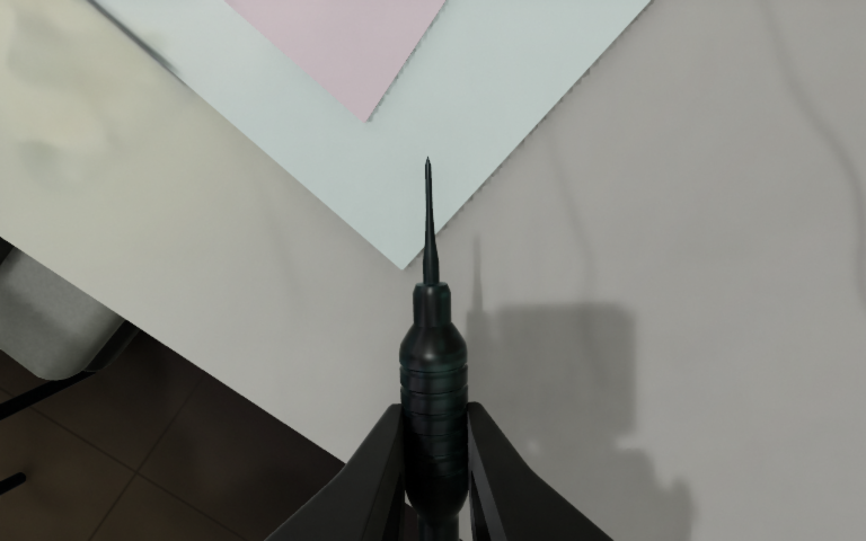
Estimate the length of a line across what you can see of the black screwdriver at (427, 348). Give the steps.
Physical span ≈ 1.5 cm
Opposite edges: (399, 349), (466, 347)
Apparent span = √((466 − 399)² + (349 − 347)²) = 67 px
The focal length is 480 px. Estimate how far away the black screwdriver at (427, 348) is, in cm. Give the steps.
Distance from the camera = focal length × physical span / apparent span = 480 × 1.5 / 67 = 10.7 cm
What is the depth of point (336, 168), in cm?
16.0
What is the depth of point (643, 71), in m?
0.157
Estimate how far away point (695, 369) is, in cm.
17.6
